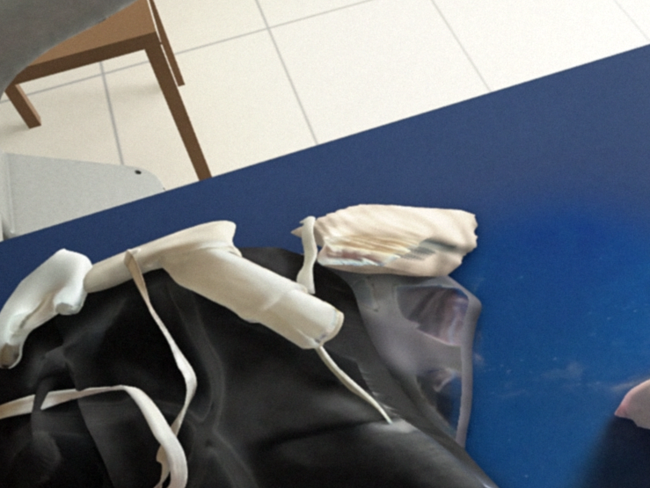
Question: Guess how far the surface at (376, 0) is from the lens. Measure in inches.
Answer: 76.7 inches

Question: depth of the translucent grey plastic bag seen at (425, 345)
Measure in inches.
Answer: 20.4 inches

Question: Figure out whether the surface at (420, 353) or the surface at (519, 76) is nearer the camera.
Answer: The surface at (420, 353)

